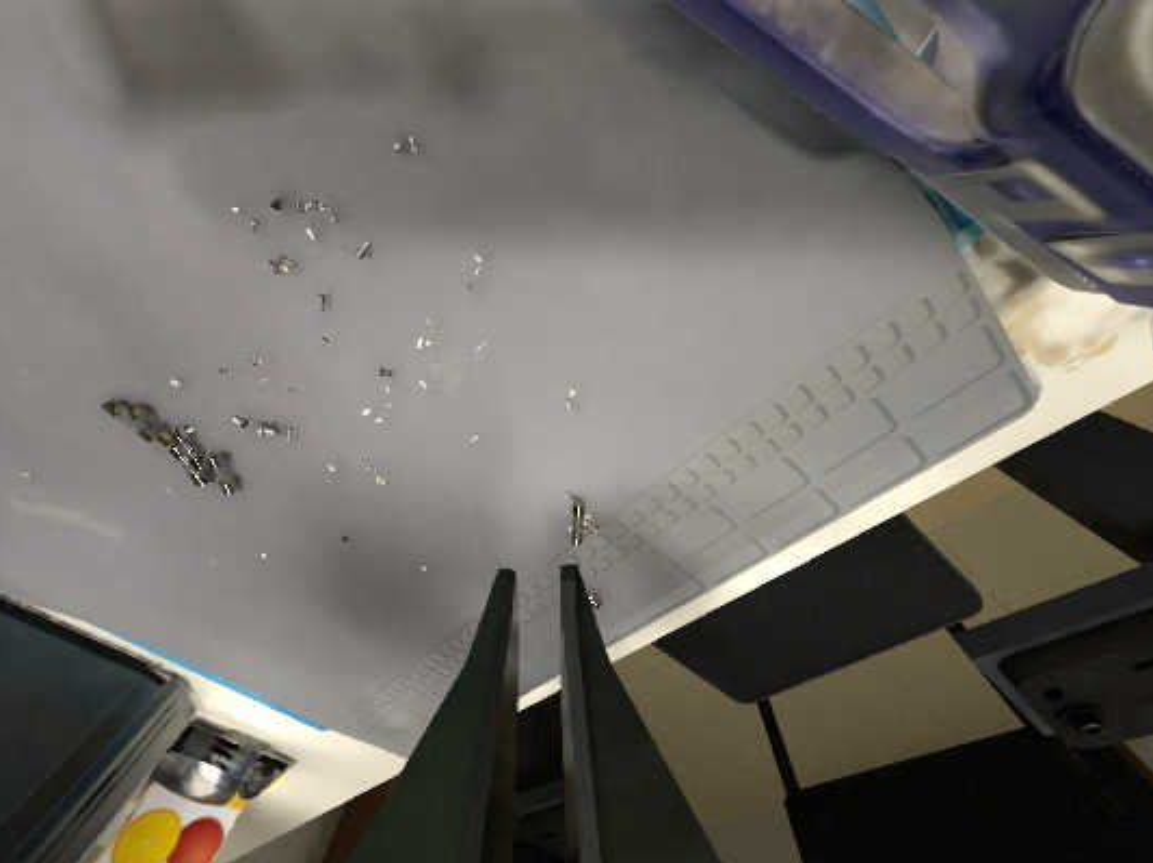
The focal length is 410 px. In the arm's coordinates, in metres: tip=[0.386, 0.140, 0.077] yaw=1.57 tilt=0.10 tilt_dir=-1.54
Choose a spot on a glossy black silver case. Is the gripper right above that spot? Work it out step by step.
Glossy black silver case: pixel (232, 760)
Where the gripper would land: (557, 485)
Offset right in the picture ≈ -0.246 m
Offset up in the picture ≈ -0.272 m
Picture right, in the arm's axes = (cos(yaw), sin(yaw)) = (cos(1.57), sin(1.57)) = (0.001, 1.000)
Picture up, in the arm's axes = (-sin(yaw), cos(yaw)) = (-1.000, 0.001)
Move = offset right · picture right + offset up · picture up = -0.246 · (0.001, 1.000) + (-0.272) · (-1.000, 0.001) = (0.272, -0.246) m
Target = tip + move = (0.386, 0.140) + (0.272, -0.246) = (0.658, -0.106) m
Length of the move = √(0.272² + (-0.246)²) = 0.367 m
Lined up (within 0.02 m)? 0.367 ≥ 0.02, so no
